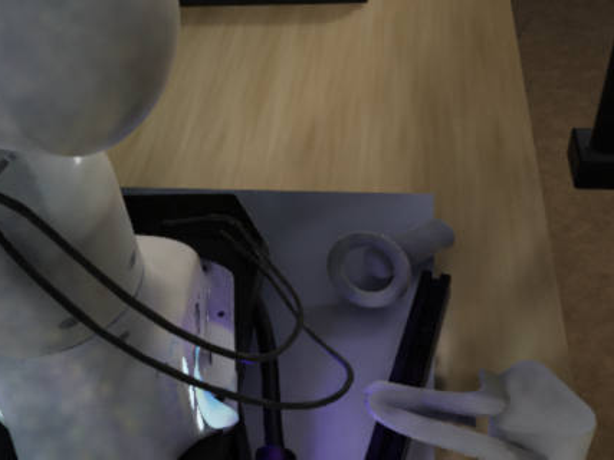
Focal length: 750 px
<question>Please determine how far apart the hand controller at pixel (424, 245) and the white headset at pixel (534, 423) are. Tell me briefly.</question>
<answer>About 8 inches, straight-line.</answer>
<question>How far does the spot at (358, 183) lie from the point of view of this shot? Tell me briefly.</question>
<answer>Around 31 inches.</answer>
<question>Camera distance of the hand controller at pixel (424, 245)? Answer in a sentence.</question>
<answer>It's roughly 27 inches from the lens.</answer>
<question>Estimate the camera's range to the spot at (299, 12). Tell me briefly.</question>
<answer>Looks like 43 inches.</answer>
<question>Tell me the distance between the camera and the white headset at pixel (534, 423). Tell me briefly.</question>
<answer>20 inches from the camera.</answer>
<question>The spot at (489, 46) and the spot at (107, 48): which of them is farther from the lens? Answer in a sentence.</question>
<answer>The spot at (489, 46) is further.</answer>
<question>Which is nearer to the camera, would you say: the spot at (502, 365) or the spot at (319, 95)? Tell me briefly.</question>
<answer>Closer: the spot at (502, 365)</answer>
